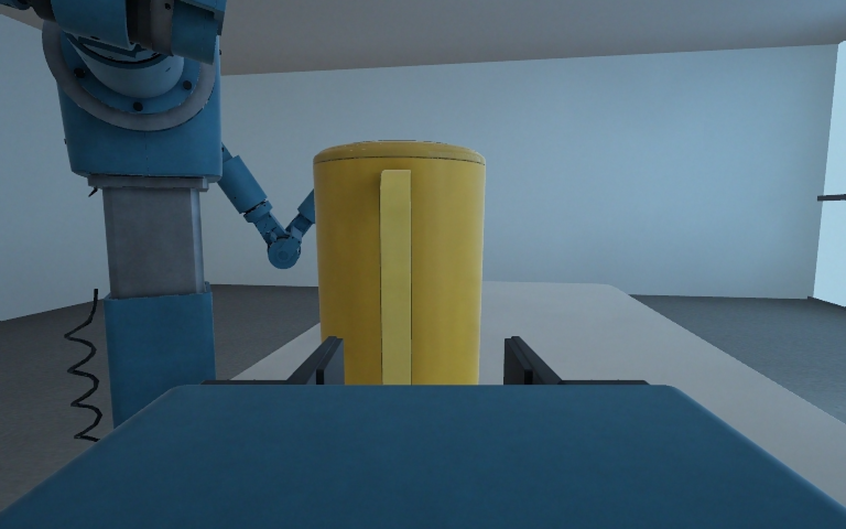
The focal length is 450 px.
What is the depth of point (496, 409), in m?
0.10
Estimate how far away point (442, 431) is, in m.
0.09
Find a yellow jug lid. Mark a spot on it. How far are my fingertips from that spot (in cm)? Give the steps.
Where the fingertips would meet: pixel (423, 361), depth ≈ 20.4 cm
Yellow jug lid: pixel (387, 146), depth ≈ 32.0 cm
Forward = object depth − fingertip depth = 32.0 − 20.4 = 11.6 cm
Right of the fingertips ≈ -2.6 cm
Down from the fingertips ≈ -12.9 cm
Total distance = √(forward² + right² + down²) = √(11.6² + (-2.6)² + (-12.9)²) = 17.5 cm
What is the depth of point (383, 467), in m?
0.08
